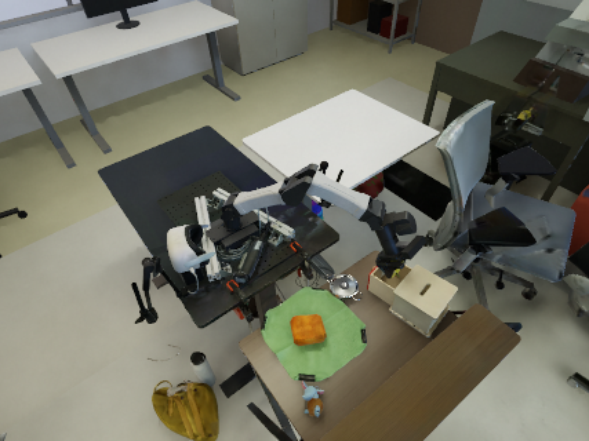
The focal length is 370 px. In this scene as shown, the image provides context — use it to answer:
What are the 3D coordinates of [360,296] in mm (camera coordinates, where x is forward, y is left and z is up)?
(1311, -231, -267)

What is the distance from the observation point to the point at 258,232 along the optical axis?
1.393 m

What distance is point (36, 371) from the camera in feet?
6.177

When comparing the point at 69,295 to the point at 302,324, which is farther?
the point at 69,295

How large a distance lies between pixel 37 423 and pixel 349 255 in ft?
5.849

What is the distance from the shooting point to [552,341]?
189.5 cm

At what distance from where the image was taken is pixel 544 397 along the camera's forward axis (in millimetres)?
1713

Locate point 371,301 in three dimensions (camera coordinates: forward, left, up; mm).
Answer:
(1298, -267, -279)

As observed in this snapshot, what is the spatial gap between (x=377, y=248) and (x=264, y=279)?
1.229 metres

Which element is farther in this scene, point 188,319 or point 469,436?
point 188,319

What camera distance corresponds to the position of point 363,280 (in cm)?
135.9

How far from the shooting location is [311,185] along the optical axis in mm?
1091

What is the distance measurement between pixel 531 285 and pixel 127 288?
226.4 centimetres

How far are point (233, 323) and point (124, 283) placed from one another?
29.10 inches

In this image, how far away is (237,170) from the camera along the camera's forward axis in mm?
1716

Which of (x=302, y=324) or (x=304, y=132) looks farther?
(x=304, y=132)

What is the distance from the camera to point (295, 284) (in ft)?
7.168
